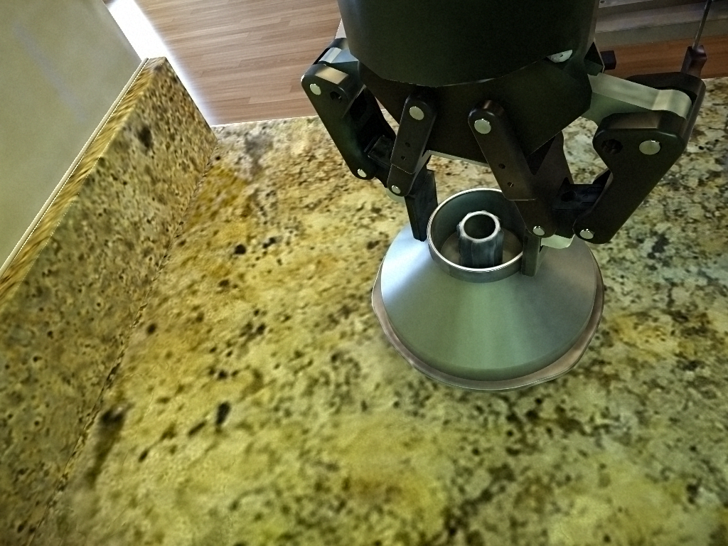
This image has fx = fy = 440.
- How far into the scene is the spot at pixel (552,411), counting from the camera? In m, please.
= 0.266
- Work out which of the spot at pixel (461,525) and the spot at pixel (416,79) is closer to the camera.
= spot at pixel (416,79)
- Camera distance of the spot at pixel (318,118)? In m, please.
= 0.475
- what is distance of the spot at pixel (160,360) to the camera
In m, please.
= 0.351
- Which is further into the scene, the spot at pixel (338,391) or the spot at pixel (350,188)?
= spot at pixel (350,188)
- need distance the spot at pixel (350,188) to the spot at pixel (318,118)
In m, please.
= 0.116
